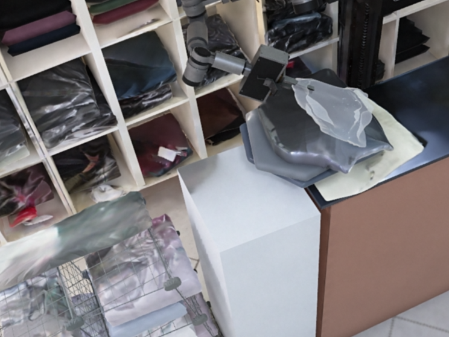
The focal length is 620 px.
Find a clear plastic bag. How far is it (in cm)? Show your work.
Position in the image: (336, 113)
Endpoints: (298, 104), (371, 120)
Size in the image = √((371 − 298)² + (120 − 104)²) = 75 px
Real size ≈ 19.0 cm
Distance from the camera = focal length × real size / size in the image = 620 × 19.0 / 75 = 157.1 cm
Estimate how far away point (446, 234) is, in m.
2.10
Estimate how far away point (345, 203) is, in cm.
167.5
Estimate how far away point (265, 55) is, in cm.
158.1
